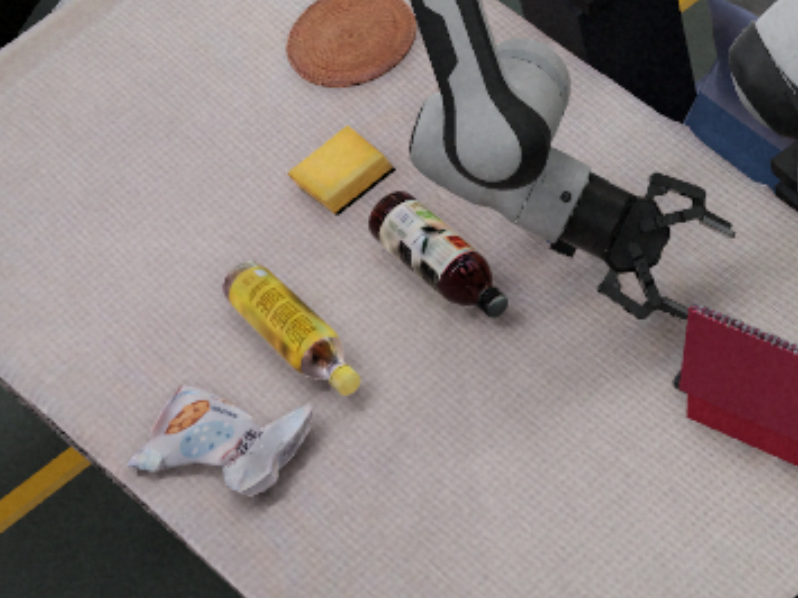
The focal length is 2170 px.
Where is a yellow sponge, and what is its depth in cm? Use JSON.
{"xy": [333, 185], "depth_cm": 242.2}
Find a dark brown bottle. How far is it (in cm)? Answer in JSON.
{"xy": [423, 257], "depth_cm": 231.8}
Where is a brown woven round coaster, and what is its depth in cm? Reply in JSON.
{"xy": [360, 34], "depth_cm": 256.9}
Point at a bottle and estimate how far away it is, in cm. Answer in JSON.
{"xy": [320, 345], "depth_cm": 227.6}
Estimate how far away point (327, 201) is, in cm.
241.4
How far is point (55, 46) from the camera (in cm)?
263.1
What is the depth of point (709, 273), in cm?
233.0
